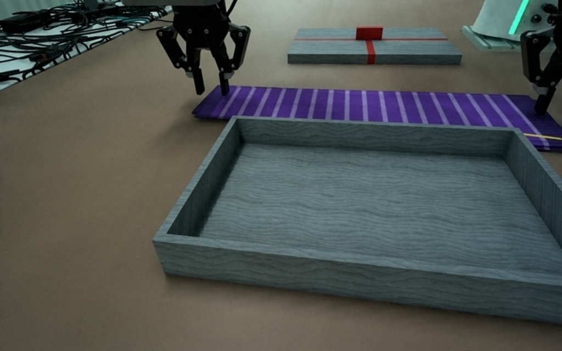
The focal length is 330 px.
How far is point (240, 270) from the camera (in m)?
0.252
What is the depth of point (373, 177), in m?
0.360
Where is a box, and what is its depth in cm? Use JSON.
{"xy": [420, 212], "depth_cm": 31.3}
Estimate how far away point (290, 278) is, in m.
0.247
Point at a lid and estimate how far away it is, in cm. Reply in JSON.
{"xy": [333, 48], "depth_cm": 70.3}
